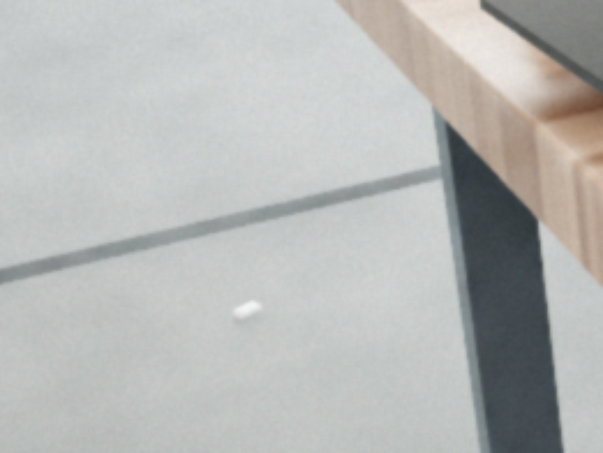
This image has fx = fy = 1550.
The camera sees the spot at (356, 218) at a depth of 2.275 metres.
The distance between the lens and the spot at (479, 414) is 1.042 metres.
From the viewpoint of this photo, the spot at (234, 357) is 1.968 metres away.
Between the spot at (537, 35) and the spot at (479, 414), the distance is 0.574 metres.
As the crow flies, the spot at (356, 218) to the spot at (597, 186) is 1.824 metres.
